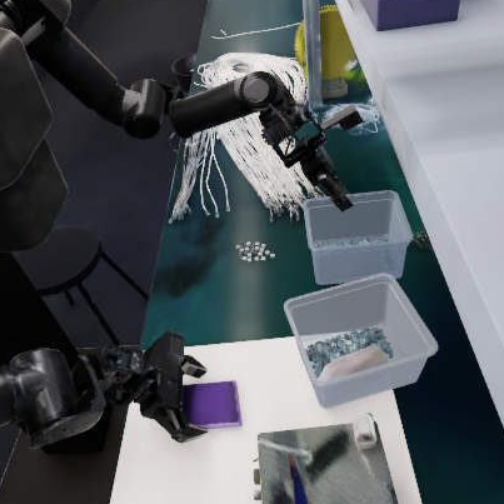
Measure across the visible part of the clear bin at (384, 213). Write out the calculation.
Physical size ≈ 20.2 cm
Opposite edges: (307, 243), (411, 232)
Size in pixels = sqrt((411 - 307)^2 + (243 - 232)^2) = 105 px
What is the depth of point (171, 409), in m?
0.771
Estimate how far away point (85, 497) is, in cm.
127.7
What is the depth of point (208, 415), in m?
0.829
